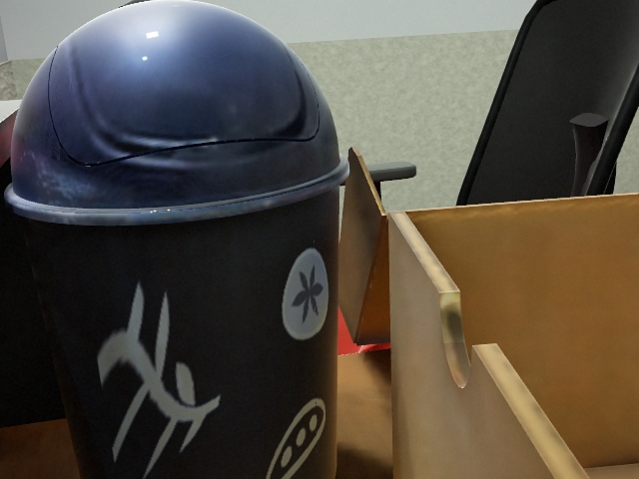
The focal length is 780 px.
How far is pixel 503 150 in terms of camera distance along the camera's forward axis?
67.22 inches

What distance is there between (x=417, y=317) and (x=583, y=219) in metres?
0.10

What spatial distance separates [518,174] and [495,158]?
0.220ft

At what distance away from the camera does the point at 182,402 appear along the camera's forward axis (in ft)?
0.94

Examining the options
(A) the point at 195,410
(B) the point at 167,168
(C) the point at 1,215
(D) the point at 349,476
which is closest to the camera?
(B) the point at 167,168

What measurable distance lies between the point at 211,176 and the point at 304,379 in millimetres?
95

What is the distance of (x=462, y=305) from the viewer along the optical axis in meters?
0.32

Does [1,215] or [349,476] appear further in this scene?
[1,215]

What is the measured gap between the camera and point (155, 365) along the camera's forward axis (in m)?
0.28

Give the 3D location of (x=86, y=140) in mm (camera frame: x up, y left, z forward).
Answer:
(33, 78, 262)

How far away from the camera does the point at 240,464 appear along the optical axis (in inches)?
11.83

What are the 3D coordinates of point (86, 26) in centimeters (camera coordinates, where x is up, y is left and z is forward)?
(7.9, 8.7, 29.1)

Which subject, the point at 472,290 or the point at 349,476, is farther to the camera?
the point at 349,476

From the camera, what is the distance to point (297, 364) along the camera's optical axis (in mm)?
303

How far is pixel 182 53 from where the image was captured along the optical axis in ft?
0.88

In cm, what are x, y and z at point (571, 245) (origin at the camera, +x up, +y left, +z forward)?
(-0.3, -10.3, 32.1)

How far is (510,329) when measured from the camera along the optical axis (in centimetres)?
32.9

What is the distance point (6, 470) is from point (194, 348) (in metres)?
0.16

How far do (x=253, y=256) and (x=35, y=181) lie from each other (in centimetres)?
8.1

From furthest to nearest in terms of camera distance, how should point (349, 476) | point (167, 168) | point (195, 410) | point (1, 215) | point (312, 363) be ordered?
point (1, 215) > point (349, 476) > point (312, 363) > point (195, 410) > point (167, 168)

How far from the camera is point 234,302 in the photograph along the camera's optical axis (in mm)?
279

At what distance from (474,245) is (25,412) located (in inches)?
10.29
